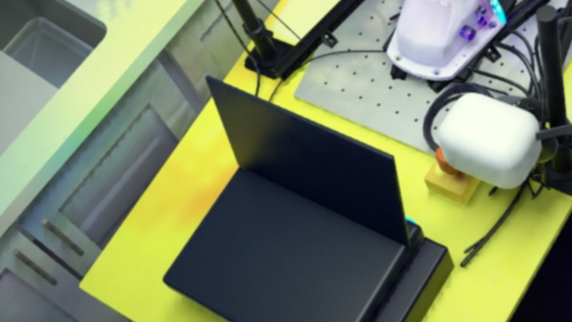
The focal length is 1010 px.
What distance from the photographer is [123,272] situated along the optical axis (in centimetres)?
184.3

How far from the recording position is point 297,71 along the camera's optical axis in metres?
1.948

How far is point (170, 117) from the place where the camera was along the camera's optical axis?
2076mm

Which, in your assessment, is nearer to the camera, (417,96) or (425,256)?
(425,256)

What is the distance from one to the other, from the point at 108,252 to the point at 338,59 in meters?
0.561

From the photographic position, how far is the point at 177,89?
2050mm

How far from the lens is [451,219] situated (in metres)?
1.698

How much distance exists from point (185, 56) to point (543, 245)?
80.9 cm

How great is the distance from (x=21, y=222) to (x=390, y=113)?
712 millimetres

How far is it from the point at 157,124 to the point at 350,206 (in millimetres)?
620

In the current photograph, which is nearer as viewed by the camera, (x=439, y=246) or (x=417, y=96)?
(x=439, y=246)

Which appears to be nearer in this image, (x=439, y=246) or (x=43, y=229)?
(x=439, y=246)

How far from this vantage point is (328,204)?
1.633m

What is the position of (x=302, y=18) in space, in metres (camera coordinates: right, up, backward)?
(0.033, 0.281, -2.008)

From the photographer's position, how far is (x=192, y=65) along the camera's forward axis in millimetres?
2062

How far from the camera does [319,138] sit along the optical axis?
1.486 m

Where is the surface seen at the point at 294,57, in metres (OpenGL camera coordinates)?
(0.015, 0.195, -1.914)

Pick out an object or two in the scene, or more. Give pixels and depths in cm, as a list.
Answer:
- laptop (317,185): 160.4 cm
